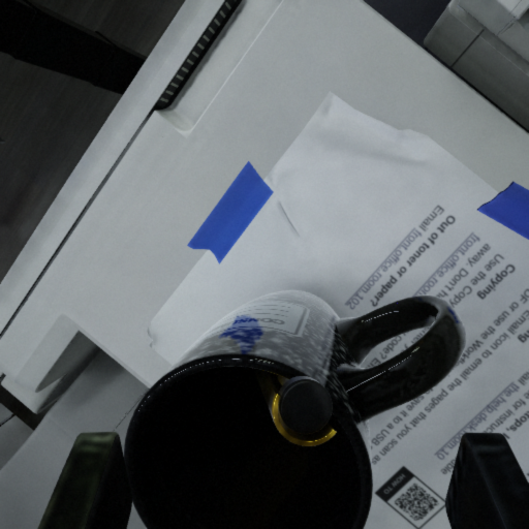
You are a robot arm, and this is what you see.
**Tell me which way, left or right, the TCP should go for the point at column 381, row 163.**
right

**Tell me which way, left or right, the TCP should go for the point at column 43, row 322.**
left

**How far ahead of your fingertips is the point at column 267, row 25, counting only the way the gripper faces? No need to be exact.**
26 centimeters

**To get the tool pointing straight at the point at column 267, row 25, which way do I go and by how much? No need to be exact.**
left 0 centimeters and up 6 centimeters

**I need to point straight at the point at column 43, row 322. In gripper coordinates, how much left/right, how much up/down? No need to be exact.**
left 16 centimeters and down 13 centimeters

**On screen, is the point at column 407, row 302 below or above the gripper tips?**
above

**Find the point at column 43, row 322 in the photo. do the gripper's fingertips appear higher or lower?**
lower

